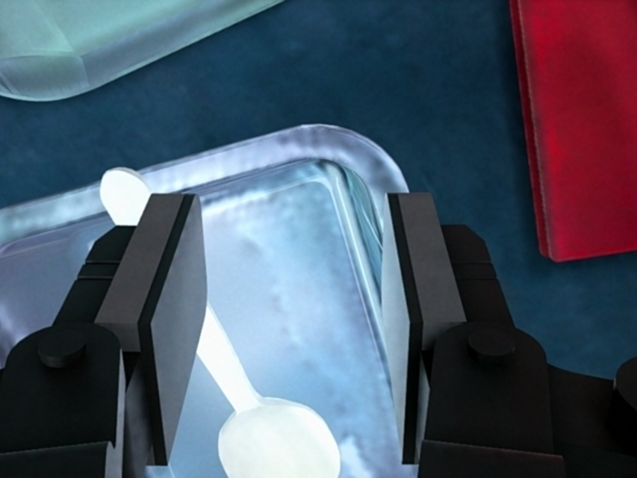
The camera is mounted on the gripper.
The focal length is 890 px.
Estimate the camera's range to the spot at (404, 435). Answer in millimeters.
That's 111 millimeters.

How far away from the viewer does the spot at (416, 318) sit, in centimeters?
It's roughly 10.3 centimeters from the lens.

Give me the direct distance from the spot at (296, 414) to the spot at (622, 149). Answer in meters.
The distance is about 0.119 meters.

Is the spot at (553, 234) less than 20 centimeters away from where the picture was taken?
nope

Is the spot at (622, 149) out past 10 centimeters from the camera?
yep

